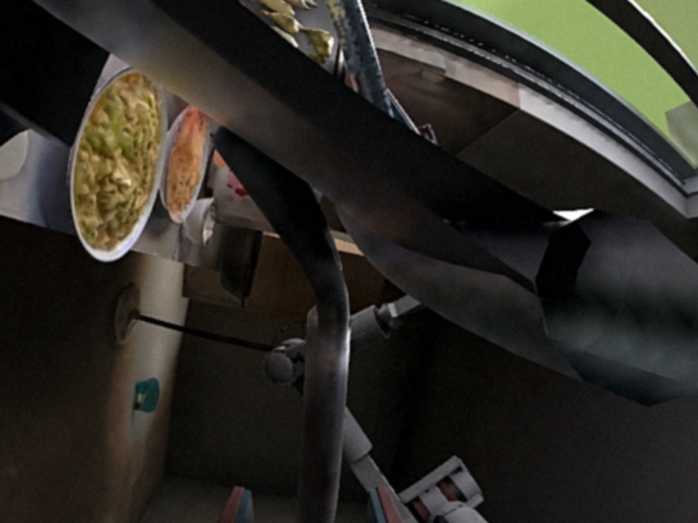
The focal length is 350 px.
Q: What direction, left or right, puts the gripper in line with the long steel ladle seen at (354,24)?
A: right
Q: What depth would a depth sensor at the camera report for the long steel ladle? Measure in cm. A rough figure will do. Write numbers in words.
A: thirteen centimetres
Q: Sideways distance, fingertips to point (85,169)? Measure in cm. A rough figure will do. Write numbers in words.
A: left: seventeen centimetres
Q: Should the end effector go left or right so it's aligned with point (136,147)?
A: left
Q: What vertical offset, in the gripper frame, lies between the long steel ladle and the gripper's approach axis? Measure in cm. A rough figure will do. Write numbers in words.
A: up: twenty-one centimetres
